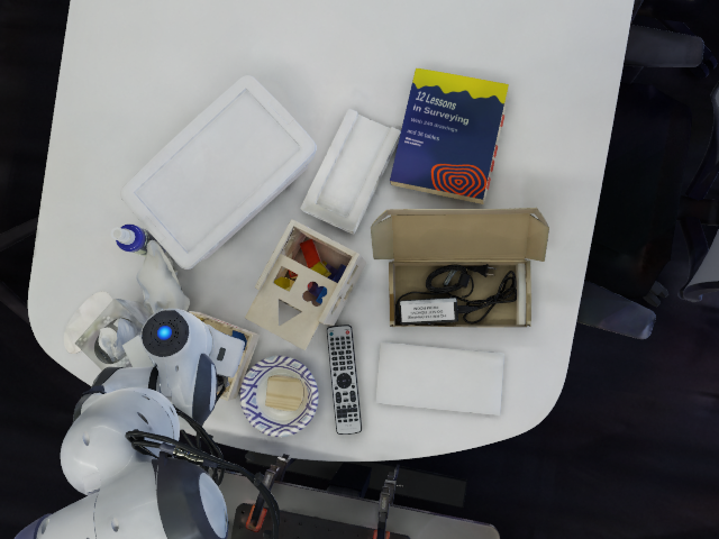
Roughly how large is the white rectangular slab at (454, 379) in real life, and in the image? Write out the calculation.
Actual size ≈ 23.5 cm
Edges: (377, 372), (502, 384)
Apparent size = √((502 - 377)² + (384 - 372)²) = 126 px
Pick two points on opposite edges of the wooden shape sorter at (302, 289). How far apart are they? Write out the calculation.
Actual size ≈ 19.6 cm
Edges: (278, 335), (330, 238)
Apparent size = √((330 - 278)² + (335 - 238)²) = 110 px
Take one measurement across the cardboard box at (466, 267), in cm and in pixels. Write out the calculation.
Actual size ≈ 26.3 cm
Edges: (388, 269), (531, 267)
Apparent size = √((531 - 388)² + (269 - 267)²) = 143 px
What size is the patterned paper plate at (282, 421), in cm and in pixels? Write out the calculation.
Actual size ≈ 15.0 cm
Edges: (251, 424), (307, 368)
Apparent size = √((307 - 251)² + (424 - 368)²) = 79 px
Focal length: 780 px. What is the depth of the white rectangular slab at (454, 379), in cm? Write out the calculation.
Depth = focal length × actual size / apparent size = 780 × 23.5 / 126 = 145.5 cm
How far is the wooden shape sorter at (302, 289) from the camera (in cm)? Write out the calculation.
Depth = focal length × actual size / apparent size = 780 × 19.6 / 110 = 139.0 cm
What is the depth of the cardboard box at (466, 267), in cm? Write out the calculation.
Depth = focal length × actual size / apparent size = 780 × 26.3 / 143 = 143.5 cm
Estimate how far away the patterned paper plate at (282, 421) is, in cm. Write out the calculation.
Depth = focal length × actual size / apparent size = 780 × 15.0 / 79 = 148.1 cm
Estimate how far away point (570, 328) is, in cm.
146.5
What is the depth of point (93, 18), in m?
1.625
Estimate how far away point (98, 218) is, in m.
1.582
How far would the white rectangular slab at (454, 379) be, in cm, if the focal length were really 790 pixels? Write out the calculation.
Depth = focal length × actual size / apparent size = 790 × 23.5 / 126 = 147.3 cm
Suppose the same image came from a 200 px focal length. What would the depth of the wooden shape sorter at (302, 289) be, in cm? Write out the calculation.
Depth = focal length × actual size / apparent size = 200 × 19.6 / 110 = 35.6 cm
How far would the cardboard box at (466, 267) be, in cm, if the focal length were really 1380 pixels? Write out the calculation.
Depth = focal length × actual size / apparent size = 1380 × 26.3 / 143 = 253.8 cm
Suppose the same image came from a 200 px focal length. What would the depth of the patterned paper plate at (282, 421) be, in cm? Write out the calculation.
Depth = focal length × actual size / apparent size = 200 × 15.0 / 79 = 38.0 cm
